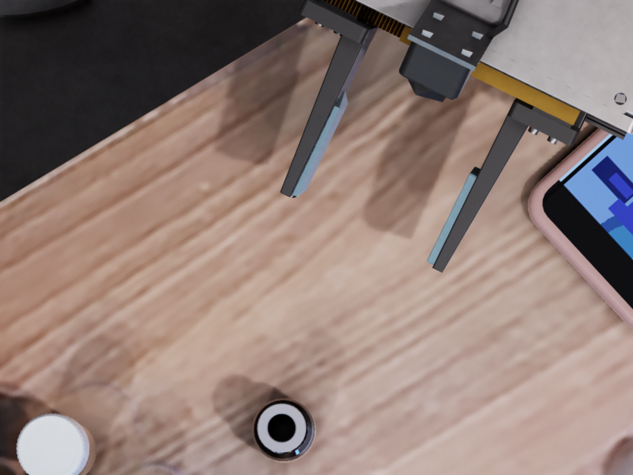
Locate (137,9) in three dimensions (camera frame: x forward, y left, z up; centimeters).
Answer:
(135.8, 9.8, 12.5)

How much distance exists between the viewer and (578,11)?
922 millimetres

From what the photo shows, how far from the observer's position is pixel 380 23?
3.119 ft

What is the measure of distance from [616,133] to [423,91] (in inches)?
3.45

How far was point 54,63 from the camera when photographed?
1.355 metres

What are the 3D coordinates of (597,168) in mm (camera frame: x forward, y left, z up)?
(1006, -114, 28)

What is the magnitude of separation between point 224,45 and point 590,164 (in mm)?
391

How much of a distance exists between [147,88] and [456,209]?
0.439m

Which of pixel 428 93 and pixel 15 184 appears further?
pixel 15 184

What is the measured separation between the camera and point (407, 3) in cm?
93.0

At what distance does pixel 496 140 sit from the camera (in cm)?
93.8

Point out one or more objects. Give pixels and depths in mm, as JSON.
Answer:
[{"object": "small dark bottle", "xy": [290, 430], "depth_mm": 1005}]

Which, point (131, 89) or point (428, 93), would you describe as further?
point (131, 89)

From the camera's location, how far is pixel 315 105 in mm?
946

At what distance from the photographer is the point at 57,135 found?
1.351 metres

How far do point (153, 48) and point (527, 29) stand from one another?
1.515ft

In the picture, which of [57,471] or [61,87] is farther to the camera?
[61,87]

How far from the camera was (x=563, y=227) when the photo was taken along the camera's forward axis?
1.003 m
